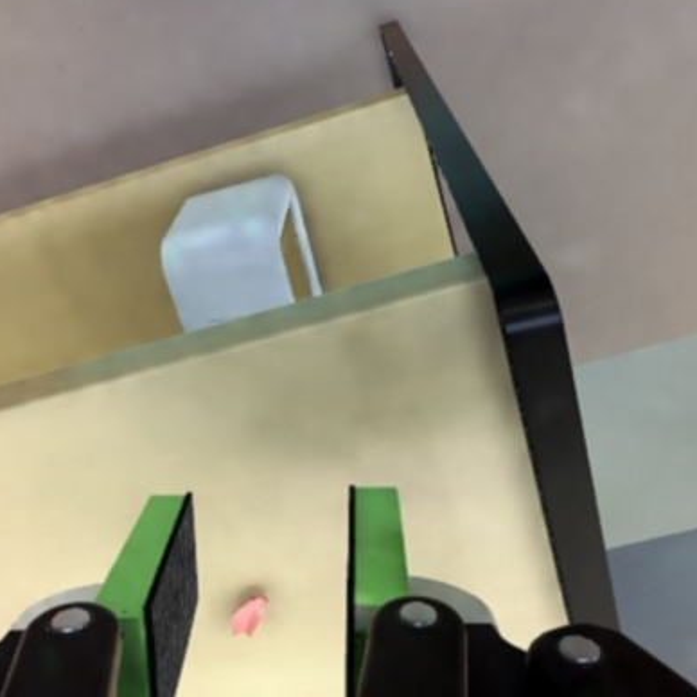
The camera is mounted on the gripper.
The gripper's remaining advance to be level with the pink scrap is fifty-four millimetres.
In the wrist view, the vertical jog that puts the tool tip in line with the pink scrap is fifty-one millimetres down.
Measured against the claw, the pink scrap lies left.
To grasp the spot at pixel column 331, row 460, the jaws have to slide right.
